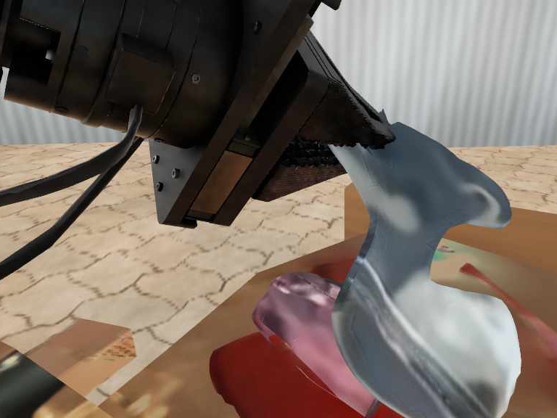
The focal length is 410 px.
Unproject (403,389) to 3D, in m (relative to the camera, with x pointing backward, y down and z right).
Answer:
(-0.127, 0.056, 0.039)

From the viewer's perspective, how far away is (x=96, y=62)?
108 millimetres

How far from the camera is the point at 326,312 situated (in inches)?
9.50

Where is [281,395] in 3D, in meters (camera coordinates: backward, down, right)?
(-0.227, 0.103, 0.002)

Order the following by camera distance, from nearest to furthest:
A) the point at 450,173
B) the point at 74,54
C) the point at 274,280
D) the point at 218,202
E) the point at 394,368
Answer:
1. the point at 74,54
2. the point at 394,368
3. the point at 218,202
4. the point at 450,173
5. the point at 274,280

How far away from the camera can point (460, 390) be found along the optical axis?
0.13 m

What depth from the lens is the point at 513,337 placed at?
0.15 metres

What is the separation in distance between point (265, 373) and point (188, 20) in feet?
0.64

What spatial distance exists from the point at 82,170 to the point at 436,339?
0.12 m

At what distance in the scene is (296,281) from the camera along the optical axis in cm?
27.1

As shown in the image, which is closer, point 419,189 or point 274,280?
point 419,189

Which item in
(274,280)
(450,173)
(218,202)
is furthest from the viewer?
(274,280)

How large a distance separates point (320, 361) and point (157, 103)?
0.17 metres

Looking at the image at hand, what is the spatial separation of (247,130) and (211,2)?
40 mm

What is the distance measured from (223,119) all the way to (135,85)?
27mm

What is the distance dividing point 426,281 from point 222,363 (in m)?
0.15

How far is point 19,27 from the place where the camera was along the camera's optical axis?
0.11 meters

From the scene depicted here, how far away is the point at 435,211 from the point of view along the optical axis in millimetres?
165

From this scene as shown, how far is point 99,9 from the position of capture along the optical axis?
0.10 meters

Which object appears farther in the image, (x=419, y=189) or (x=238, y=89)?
(x=419, y=189)

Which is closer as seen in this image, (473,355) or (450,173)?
(473,355)

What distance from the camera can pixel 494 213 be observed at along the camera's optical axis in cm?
17.9

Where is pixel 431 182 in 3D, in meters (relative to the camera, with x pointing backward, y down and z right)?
(-0.174, -0.011, 0.066)
